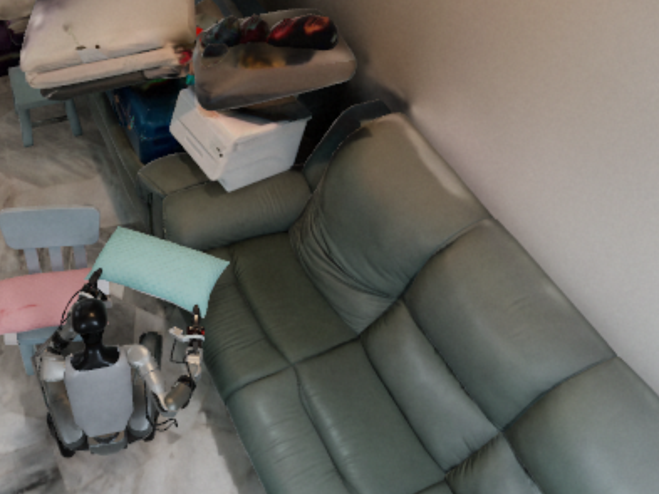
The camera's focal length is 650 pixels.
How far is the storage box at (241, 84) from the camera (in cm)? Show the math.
True size ~ 52.5 cm
Edge pixels: (192, 52), (304, 126)
Apparent size = sqrt((304 - 192)**2 + (126 - 52)**2) = 134 px
Distance from the camera = focal length * true size / apparent size = 650 * 52.5 / 134 = 254.7 cm
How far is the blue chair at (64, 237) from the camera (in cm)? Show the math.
True size ~ 35.5 cm
Edge pixels: (5, 241), (98, 235)
Apparent size = sqrt((98 - 5)**2 + (241 - 235)**2) = 93 px
Distance from the camera = focal length * true size / apparent size = 650 * 35.5 / 93 = 248.1 cm
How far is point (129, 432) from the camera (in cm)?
229.9
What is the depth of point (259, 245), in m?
2.659
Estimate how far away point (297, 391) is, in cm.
229.2
